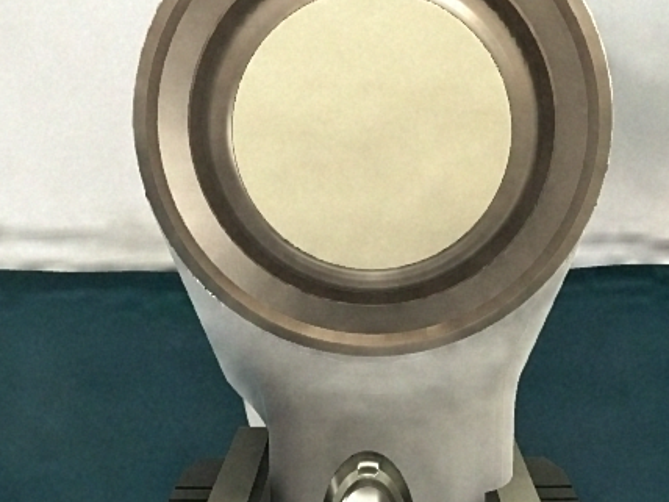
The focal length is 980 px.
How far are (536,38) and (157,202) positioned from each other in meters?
0.047

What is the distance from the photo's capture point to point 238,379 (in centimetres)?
14.7

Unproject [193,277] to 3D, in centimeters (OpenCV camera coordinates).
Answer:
(-1.7, 0.3, 11.9)

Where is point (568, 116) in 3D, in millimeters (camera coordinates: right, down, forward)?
(26, -15, 110)

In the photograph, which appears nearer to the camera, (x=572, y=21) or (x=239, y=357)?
(x=572, y=21)

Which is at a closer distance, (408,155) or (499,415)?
(408,155)

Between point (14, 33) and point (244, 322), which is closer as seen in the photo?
point (244, 322)

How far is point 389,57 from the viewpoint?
9.9 cm

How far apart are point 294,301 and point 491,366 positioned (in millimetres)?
26

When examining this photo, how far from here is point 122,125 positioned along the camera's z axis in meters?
0.253

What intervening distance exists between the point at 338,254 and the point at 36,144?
0.171m

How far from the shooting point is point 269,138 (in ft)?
0.334

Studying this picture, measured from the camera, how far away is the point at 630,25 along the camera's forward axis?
0.245m

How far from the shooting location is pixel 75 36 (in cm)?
25.0

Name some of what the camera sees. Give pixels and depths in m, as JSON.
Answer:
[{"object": "white handheld appliance", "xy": [302, 193], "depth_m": 0.103}]

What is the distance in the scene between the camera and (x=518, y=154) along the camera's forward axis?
3.99 inches

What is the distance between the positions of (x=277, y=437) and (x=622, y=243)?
15.3cm

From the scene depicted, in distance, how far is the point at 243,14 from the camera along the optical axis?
110mm
